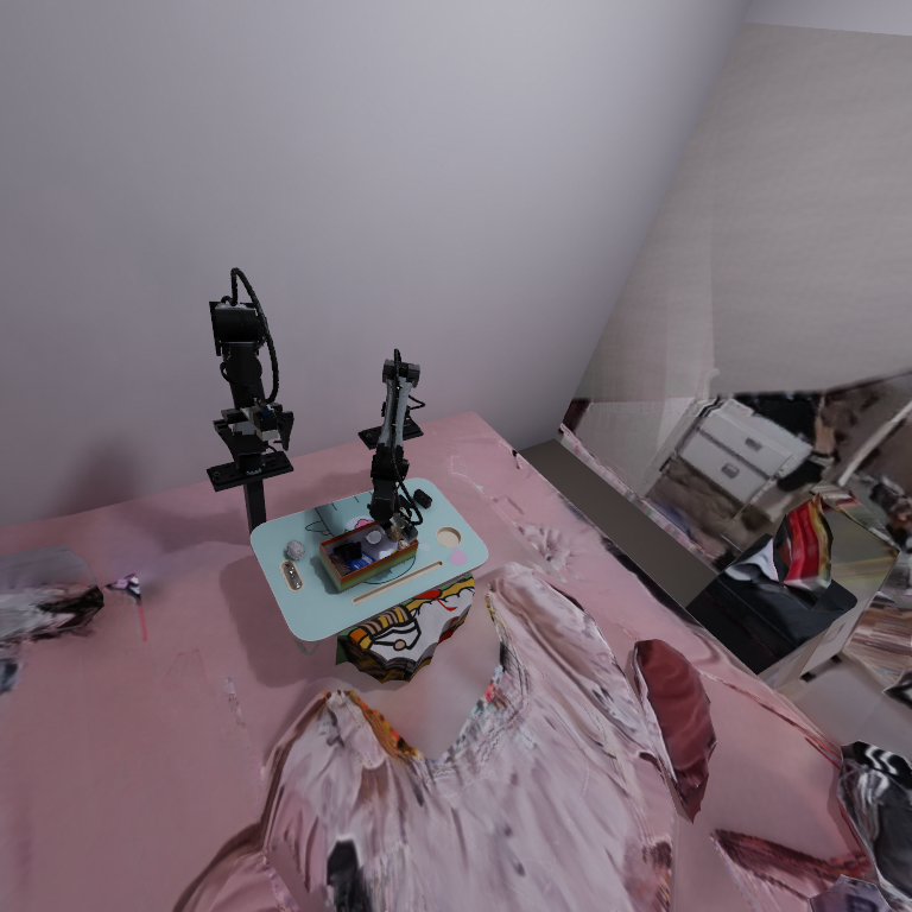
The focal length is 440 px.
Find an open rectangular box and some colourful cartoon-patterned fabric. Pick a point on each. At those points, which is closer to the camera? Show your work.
Open rectangular box: pixel (381, 555), depth ≈ 125.1 cm
Colourful cartoon-patterned fabric: pixel (381, 637), depth ≈ 102.7 cm
Comparison: 102.7 < 125.1
Answer: colourful cartoon-patterned fabric
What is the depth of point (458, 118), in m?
1.343
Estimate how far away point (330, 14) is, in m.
1.023
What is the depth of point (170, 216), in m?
1.079
